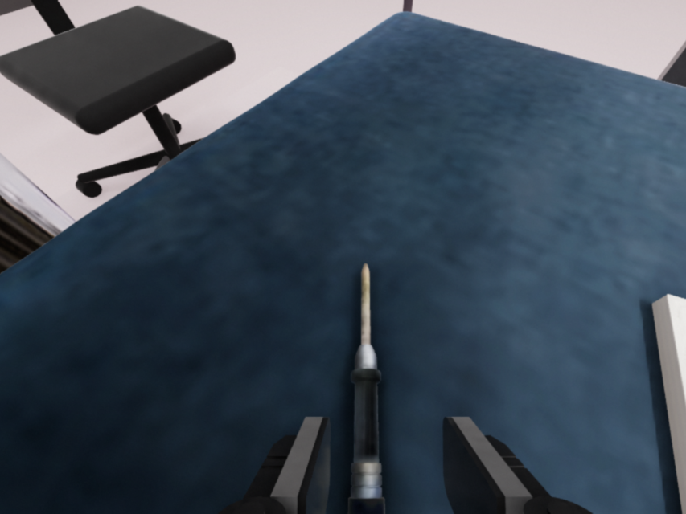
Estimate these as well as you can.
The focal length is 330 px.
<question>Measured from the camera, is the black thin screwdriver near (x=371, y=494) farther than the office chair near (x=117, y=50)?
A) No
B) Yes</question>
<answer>A)</answer>
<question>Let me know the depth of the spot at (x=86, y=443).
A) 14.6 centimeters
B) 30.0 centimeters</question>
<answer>A)</answer>
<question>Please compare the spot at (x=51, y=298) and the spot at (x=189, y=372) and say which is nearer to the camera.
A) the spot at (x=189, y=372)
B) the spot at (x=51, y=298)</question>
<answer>A)</answer>
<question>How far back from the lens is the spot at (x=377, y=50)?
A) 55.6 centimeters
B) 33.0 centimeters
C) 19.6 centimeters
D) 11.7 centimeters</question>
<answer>B)</answer>
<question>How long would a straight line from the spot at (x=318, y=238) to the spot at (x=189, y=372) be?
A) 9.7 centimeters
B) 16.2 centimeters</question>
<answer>A)</answer>
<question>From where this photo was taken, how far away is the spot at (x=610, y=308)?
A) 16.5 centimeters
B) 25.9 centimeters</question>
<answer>A)</answer>
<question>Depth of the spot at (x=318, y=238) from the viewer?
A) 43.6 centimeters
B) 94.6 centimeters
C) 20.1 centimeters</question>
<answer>C)</answer>
